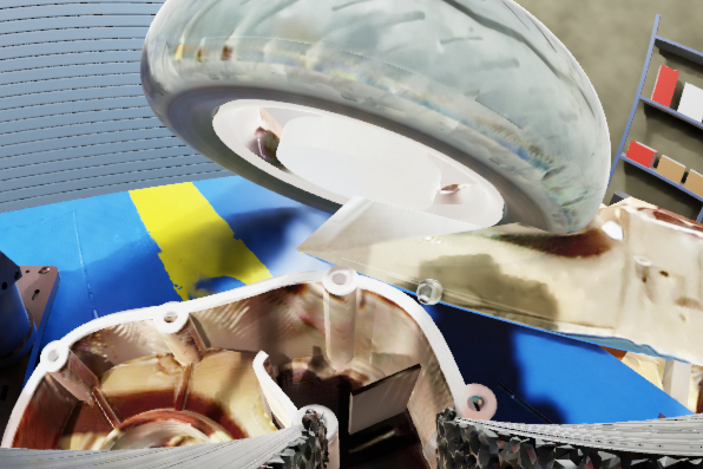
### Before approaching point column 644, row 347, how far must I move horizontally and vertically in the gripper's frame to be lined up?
Right by 20.1 cm / down by 3.2 cm.

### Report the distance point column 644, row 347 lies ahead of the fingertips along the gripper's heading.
~12.8 cm.

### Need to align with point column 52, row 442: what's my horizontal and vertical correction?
Left by 13.0 cm / down by 3.8 cm.

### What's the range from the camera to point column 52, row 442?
~10.9 cm.

